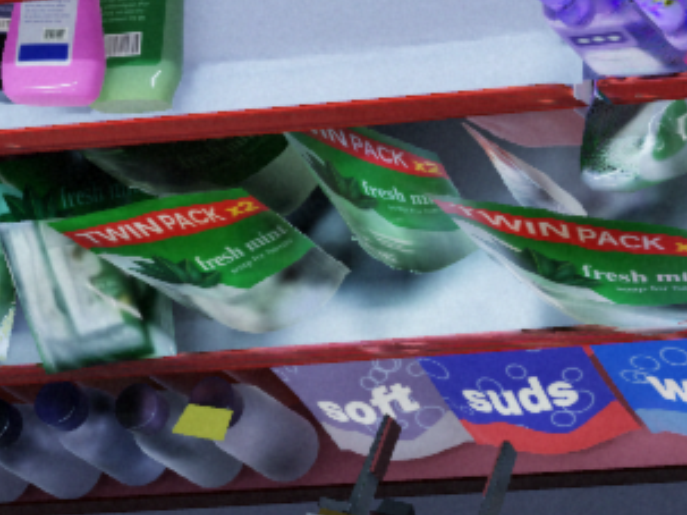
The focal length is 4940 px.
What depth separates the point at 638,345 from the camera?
4113mm

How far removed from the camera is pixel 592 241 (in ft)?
12.342

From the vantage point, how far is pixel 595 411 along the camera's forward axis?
4.222 meters

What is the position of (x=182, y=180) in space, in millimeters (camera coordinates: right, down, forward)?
(-130, -62, 3983)

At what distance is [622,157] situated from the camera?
3774 mm

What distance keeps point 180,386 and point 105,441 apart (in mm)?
82

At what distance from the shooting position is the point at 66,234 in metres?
3.880

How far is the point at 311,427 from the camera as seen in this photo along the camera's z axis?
4373 mm

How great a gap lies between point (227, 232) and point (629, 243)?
33.9cm

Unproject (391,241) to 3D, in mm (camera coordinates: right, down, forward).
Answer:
(38, -13, 3969)

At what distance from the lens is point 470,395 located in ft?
13.838

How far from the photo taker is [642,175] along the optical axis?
12.382 ft

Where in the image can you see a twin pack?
(633, 280)
